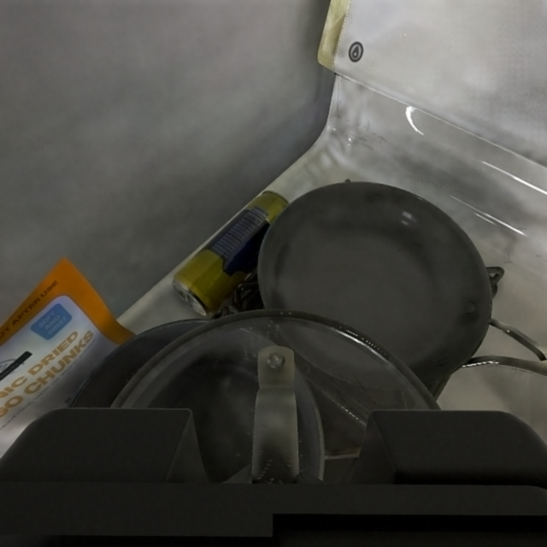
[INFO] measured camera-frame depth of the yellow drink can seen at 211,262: 36.7 cm
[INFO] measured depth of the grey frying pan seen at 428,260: 37.7 cm
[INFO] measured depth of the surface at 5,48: 20.9 cm
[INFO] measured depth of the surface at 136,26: 26.1 cm
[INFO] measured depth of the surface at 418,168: 46.6 cm
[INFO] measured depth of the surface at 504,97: 32.2 cm
